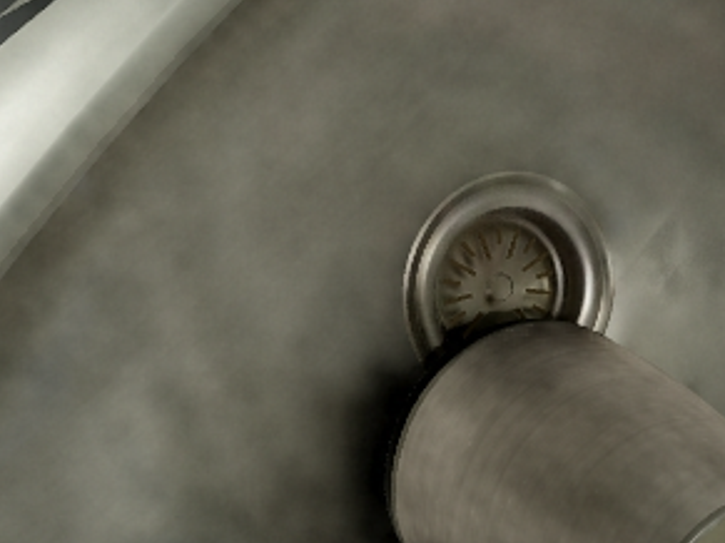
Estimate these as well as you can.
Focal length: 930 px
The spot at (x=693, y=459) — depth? 12.5 inches
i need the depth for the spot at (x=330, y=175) 17.1 inches
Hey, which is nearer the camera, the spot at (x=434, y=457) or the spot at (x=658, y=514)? the spot at (x=658, y=514)
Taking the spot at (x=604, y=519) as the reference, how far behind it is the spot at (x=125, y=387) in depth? 3.9 inches
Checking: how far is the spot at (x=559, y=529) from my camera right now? 12.9 inches
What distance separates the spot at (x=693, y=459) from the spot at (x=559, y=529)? 2.1 inches
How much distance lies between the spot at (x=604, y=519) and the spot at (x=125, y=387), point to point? 8.4 inches
